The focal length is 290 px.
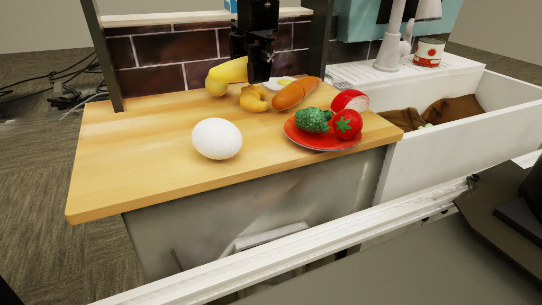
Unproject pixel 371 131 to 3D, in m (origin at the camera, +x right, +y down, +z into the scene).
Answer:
(0.129, -0.027, 0.377)

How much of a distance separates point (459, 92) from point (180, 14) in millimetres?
581

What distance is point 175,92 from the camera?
0.47 meters

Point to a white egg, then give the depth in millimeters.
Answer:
(207, 136), 291 millimeters

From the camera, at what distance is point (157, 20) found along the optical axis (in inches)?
15.87

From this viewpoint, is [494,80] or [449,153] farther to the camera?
[494,80]

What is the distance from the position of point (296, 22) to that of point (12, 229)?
42.75 inches

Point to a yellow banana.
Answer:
(234, 70)

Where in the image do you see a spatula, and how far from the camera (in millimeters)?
(334, 79), 517 millimeters

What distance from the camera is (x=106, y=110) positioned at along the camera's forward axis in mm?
410

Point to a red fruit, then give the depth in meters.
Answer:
[344, 122], 0.326 meters

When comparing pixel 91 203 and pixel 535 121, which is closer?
pixel 91 203

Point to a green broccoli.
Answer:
[319, 120]

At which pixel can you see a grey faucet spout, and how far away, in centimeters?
[425, 15], 45.7 centimeters

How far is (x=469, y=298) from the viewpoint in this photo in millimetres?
228

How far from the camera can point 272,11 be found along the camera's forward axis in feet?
1.19

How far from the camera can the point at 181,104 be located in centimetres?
43.2

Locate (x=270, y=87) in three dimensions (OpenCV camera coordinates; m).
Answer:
(-0.001, -0.107, 0.481)

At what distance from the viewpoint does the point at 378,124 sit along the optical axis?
0.39 meters

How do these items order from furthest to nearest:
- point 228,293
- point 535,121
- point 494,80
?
1. point 494,80
2. point 535,121
3. point 228,293

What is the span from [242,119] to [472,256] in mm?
289

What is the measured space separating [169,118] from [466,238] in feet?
1.19

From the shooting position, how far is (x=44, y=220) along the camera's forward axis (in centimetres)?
97.7
